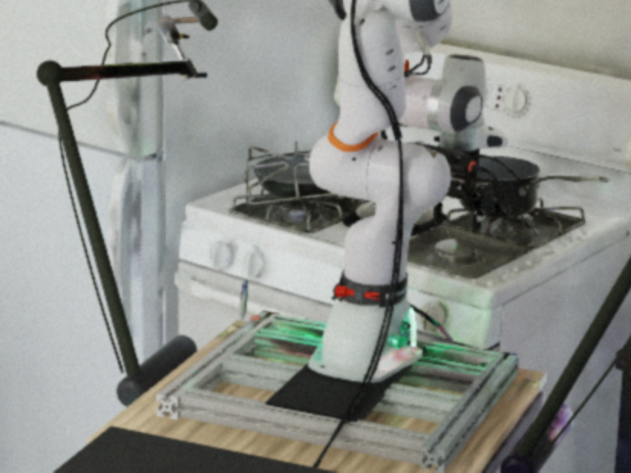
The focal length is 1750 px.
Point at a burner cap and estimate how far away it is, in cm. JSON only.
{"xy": [457, 244], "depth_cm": 345.1}
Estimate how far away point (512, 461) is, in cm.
281.6
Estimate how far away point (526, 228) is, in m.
3.601
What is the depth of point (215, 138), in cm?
372.4
